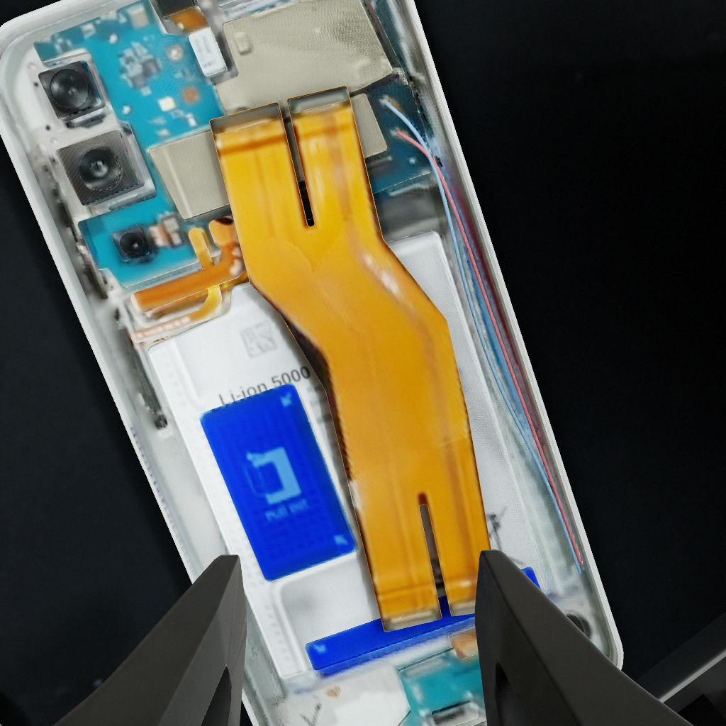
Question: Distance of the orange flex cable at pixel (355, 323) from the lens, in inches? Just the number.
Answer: 5.4

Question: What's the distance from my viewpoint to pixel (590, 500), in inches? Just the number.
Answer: 6.1

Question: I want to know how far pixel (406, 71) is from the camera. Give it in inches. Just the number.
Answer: 5.3

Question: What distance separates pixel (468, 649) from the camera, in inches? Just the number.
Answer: 5.9

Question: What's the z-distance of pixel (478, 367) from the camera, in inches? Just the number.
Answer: 5.6

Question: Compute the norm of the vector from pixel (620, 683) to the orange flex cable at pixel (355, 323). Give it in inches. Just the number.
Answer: 3.2

